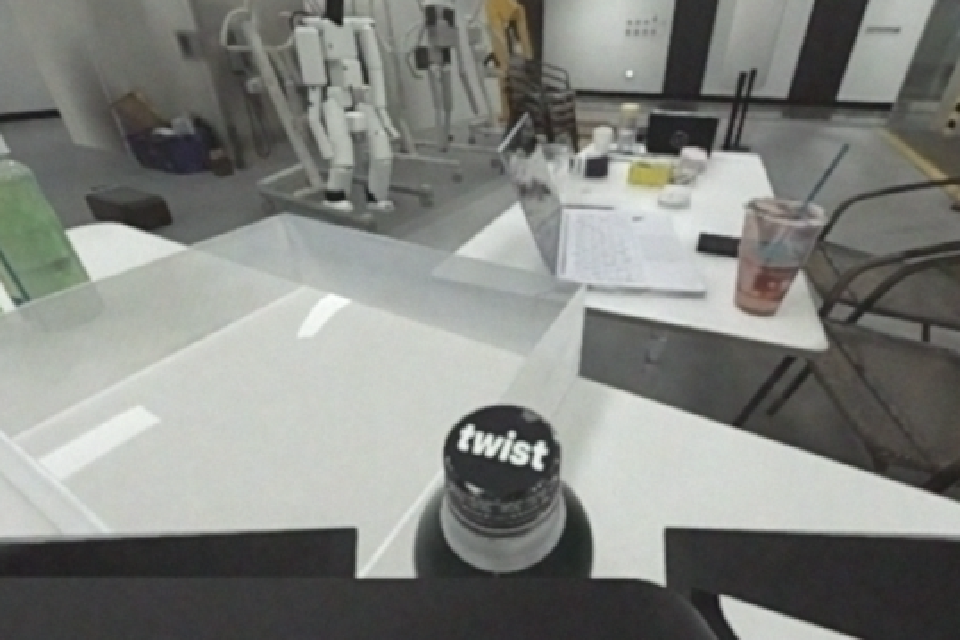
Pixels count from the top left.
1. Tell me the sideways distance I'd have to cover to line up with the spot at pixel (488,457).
That's 7 millimetres left.
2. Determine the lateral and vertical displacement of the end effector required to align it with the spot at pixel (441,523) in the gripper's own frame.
Move 23 millimetres left and 11 millimetres down.
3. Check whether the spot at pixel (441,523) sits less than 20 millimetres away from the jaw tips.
No.
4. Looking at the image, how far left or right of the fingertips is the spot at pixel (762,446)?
About 172 millimetres right, I think.
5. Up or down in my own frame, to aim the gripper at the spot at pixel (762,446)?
You'd move down.
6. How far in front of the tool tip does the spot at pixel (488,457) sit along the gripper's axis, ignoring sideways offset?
It's 30 millimetres.
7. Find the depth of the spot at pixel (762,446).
I'd say 297 millimetres.
